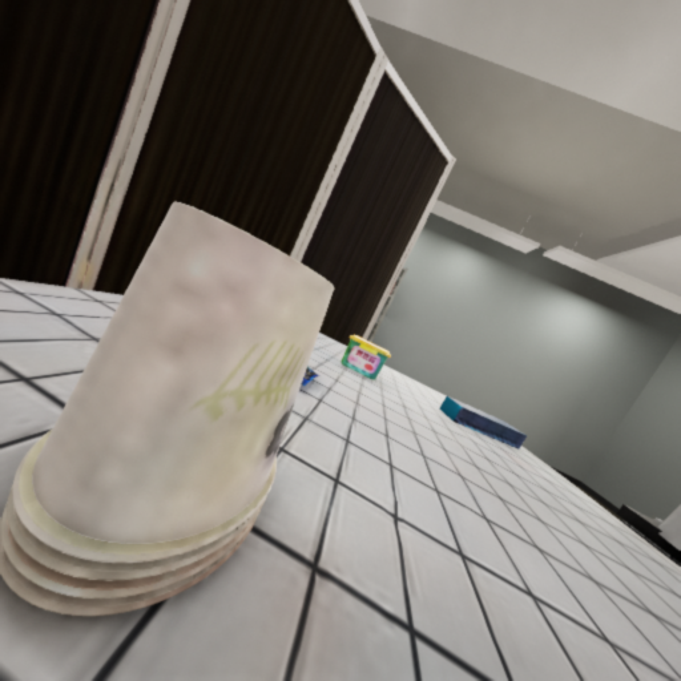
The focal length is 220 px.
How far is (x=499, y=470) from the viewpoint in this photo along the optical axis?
0.272 meters

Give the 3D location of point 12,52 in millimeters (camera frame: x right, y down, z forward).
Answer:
(-523, -459, 347)

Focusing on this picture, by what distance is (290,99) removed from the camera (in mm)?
696

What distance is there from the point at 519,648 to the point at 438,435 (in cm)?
21.2

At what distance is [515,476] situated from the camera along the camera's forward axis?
0.275m

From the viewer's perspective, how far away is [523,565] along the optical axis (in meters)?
0.130

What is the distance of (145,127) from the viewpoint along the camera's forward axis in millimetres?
543

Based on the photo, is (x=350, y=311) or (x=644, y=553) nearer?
(x=644, y=553)

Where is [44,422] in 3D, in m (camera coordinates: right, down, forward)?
(-0.116, 0.032, 0.086)

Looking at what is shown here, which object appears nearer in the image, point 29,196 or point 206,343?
point 206,343

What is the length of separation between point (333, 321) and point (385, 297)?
1.032 ft

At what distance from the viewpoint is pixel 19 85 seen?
36.6 centimetres

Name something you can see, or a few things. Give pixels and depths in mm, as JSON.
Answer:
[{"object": "paper cup", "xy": [123, 605], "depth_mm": 53}, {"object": "green container", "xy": [373, 367], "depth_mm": 418}, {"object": "blue box", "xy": [479, 427], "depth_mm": 410}]

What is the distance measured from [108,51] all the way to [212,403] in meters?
0.850

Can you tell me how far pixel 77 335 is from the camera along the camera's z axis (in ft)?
0.475

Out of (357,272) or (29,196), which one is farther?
(357,272)

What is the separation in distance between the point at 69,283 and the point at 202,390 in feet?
2.776

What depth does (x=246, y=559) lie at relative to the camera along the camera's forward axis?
74 millimetres
